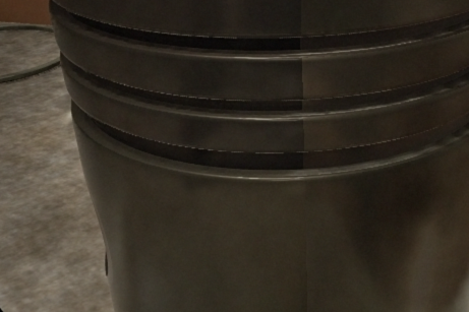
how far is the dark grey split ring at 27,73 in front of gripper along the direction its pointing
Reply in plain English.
The forward offset of the dark grey split ring at 27,73 from the gripper's fingertips along the gripper's pointing direction is 294mm.
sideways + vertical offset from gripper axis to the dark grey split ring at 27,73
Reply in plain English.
The alignment correction needed for the dark grey split ring at 27,73 in the tool frame is 150mm left and 49mm down.
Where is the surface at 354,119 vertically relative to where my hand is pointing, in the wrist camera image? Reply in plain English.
According to the wrist camera, the surface at 354,119 sits relative to the claw's center line at 23mm up.
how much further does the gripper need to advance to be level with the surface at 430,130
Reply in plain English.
Looking down the gripper's axis, the fingertips are behind the surface at 430,130 by 35mm.
